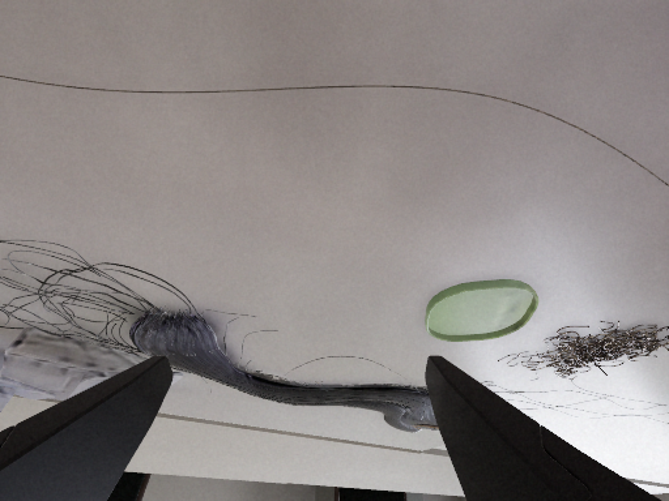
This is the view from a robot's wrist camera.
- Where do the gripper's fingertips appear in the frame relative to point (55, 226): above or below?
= Below.
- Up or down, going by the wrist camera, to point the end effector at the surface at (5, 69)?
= up
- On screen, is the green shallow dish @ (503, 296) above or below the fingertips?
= Above.
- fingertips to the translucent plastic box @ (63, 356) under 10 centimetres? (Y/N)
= N.
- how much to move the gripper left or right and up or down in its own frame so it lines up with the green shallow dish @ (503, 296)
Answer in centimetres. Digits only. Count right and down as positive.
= +11.5, +2.8
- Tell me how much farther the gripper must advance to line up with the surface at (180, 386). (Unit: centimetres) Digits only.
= 15.2
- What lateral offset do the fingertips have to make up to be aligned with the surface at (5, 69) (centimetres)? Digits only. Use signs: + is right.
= -9.4
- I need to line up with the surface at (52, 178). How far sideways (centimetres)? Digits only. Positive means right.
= -10.7
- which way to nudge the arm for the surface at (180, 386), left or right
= left
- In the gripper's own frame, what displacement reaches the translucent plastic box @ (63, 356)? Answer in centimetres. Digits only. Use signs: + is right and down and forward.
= -18.9, +9.0, +9.5
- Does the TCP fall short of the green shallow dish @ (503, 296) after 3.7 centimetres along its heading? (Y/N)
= Y.
